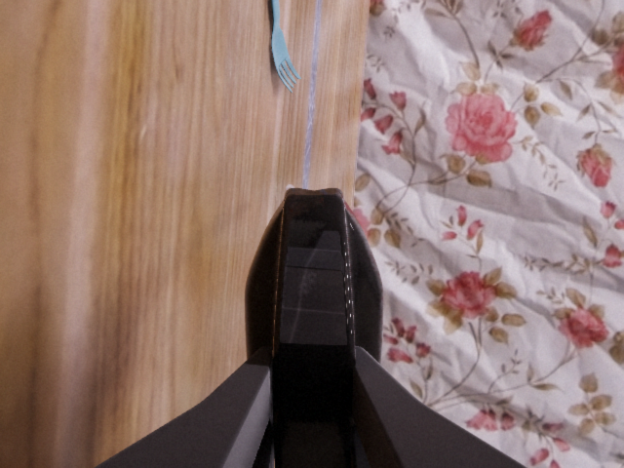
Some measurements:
**Question:** The gripper must shift which way to line up with the blue toy fork at (278, 45), left or right?
A) right
B) left
**Answer:** B

**Question:** The blue toy fork at (278, 45) — how far ahead of the fingertips along the approach axis?
A) 39 centimetres
B) 68 centimetres
C) 22 centimetres
D) 13 centimetres
**Answer:** C

**Question:** Am I supposed to move up or down in my camera frame to point at the blue toy fork at (278, 45)?
A) up
B) down
**Answer:** A

